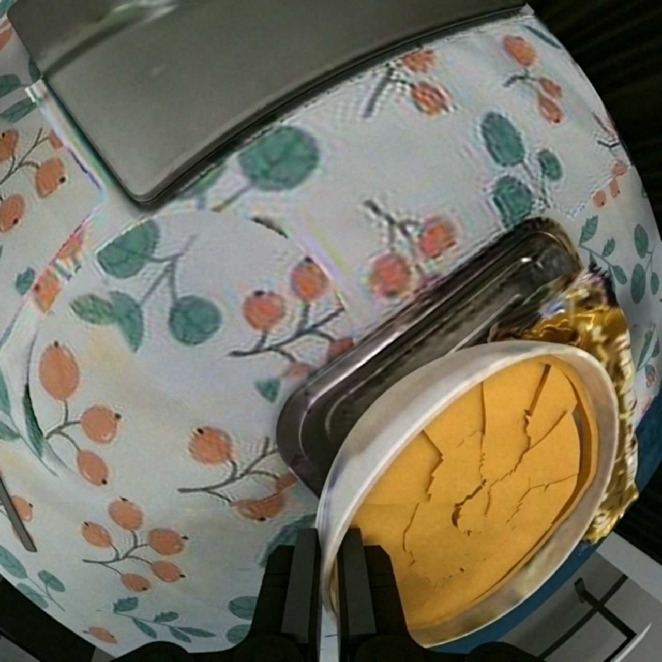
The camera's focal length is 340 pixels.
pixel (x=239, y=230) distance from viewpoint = 0.135 m
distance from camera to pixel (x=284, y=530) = 0.157 m
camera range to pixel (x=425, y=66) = 0.140 m
